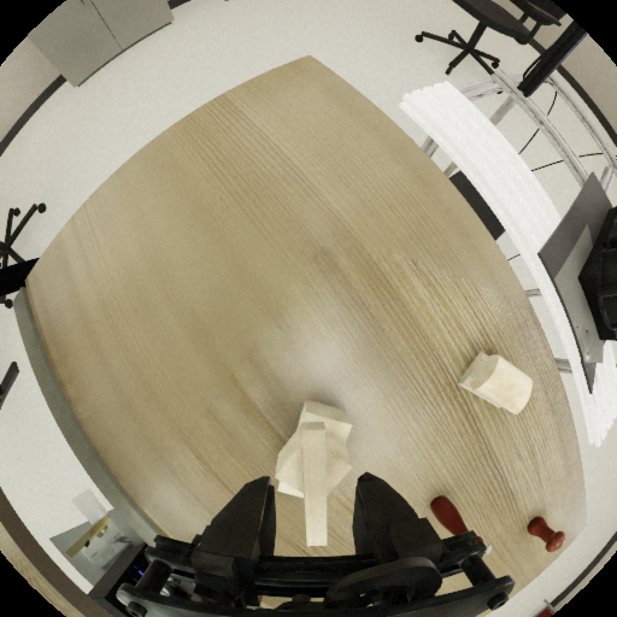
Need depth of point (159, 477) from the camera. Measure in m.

0.174

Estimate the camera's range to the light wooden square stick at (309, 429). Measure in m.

0.102

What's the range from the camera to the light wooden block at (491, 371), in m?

0.155

